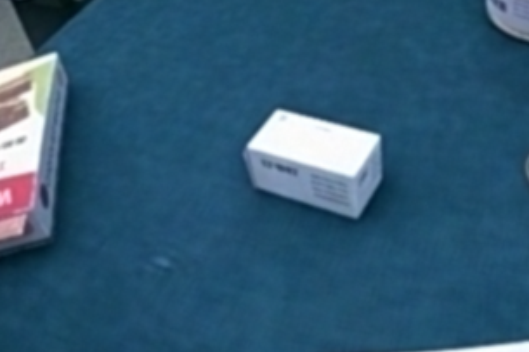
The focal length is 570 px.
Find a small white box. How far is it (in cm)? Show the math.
Pixel: (314, 163)
Edge pixels: (249, 143), (379, 180)
Span in pixels = √((379 − 249)² + (180 − 143)²) = 135 px
Real span ≈ 6.7 cm
Depth = focal length × real span / span in pixels = 570 × 6.7 / 135 = 28.3 cm
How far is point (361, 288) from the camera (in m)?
0.246
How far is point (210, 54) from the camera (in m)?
0.398
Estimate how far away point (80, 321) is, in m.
0.248
